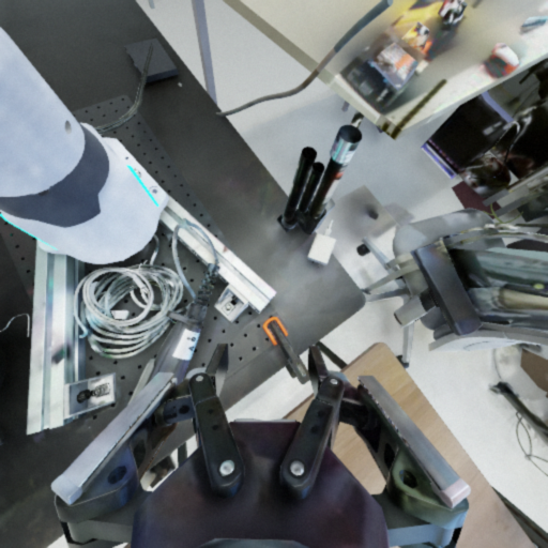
The sideways and vertical offset from the gripper's axis to the white charger seen at (323, 250) is 9.4 centimeters right and 4.9 centimeters up.
The approach depth from the fingertips to the black cylinder seen at (170, 355) is about 9.8 centimeters.
Aligning the fingers with the black cylinder seen at (170, 355), as seen in the wrist camera, takes a vertical move of 7.1 centimeters down.
To line the gripper up with pixel (90, 397) in its own frame, it must move 13.4 centimeters down.
Seen from the wrist camera, pixel (109, 180) sits off the gripper axis vertically, at 14.8 centimeters up.
Reaching pixel (174, 278) means the fingers travel 14.7 centimeters left, 1.6 centimeters up and 16.7 centimeters forward.
In the pointing direction, the distance still to close between the jaws and the white charger seen at (323, 250) is 23.6 centimeters.
